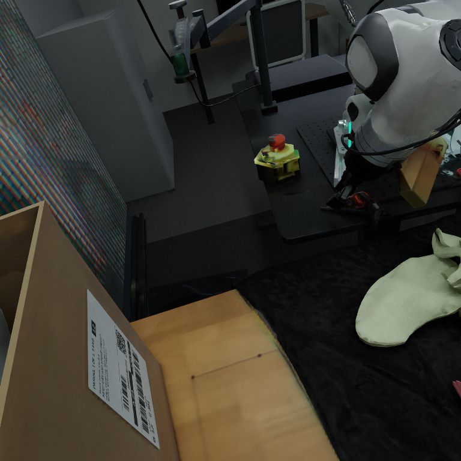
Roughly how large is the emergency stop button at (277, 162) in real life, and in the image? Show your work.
True size ≈ 12.7 cm
Endpoints: (273, 134), (280, 184)
Apparent size = √((280 − 273)² + (184 − 134)²) = 50 px
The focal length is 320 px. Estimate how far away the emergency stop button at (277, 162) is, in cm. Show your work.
Distance = focal length × true size ÷ apparent size = 320 × 12.7 ÷ 50 = 81.3 cm
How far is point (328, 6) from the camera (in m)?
0.616
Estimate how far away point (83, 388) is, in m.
0.228
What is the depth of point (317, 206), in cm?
73.7
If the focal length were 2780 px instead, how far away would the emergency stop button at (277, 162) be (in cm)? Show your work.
Distance = focal length × true size ÷ apparent size = 2780 × 12.7 ÷ 50 = 706.1 cm
